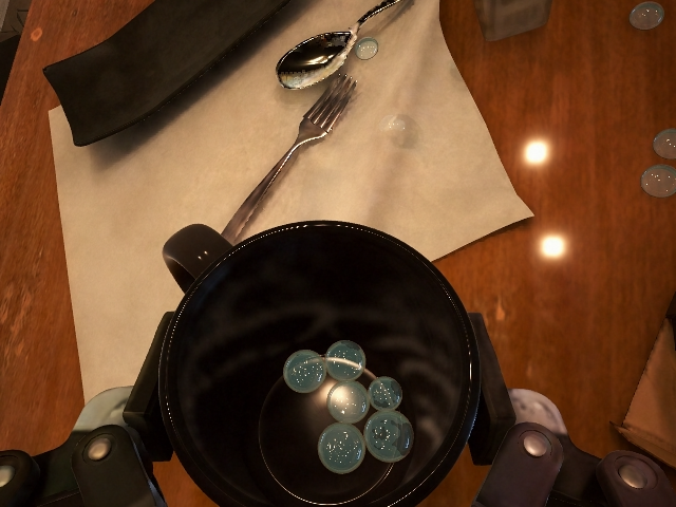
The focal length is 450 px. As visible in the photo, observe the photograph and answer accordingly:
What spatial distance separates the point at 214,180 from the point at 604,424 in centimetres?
29.8

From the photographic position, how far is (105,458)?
0.095 metres

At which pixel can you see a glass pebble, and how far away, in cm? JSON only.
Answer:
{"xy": [653, 18], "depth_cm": 26.8}

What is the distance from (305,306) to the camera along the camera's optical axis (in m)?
0.175

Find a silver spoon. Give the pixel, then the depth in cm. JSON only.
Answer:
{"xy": [329, 55], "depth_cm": 33.7}

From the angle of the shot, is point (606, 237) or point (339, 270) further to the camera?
point (606, 237)

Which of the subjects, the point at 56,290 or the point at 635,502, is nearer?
the point at 635,502

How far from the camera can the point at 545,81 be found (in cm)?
28.7

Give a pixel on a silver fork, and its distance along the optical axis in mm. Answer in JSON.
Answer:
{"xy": [308, 126], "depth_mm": 326}

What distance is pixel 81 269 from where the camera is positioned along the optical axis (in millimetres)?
362

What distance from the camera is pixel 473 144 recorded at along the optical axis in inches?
11.38

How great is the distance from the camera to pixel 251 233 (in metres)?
0.323

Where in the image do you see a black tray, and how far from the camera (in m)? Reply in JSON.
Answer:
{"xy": [163, 35], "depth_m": 0.384}

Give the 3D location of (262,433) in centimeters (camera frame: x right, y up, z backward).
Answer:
(-3.2, -7.7, -19.0)

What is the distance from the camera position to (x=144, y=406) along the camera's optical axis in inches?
4.23

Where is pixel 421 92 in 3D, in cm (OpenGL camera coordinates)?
(5.8, 11.0, -30.5)

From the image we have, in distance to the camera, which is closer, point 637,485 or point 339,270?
point 637,485

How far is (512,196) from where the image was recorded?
273mm

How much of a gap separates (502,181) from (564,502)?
8.49 inches

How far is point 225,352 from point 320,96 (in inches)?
9.32

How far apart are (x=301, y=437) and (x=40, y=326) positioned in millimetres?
288
